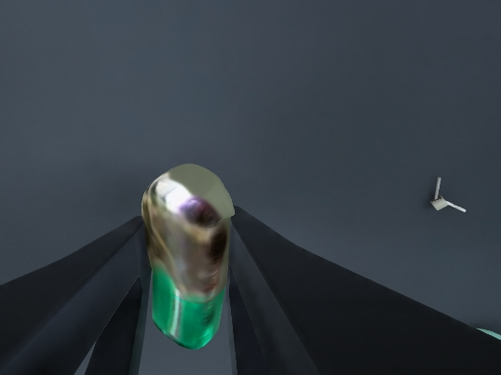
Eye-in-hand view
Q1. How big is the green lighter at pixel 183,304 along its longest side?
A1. approx. 4.2 centimetres

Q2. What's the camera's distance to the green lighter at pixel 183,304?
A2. approx. 7.9 centimetres

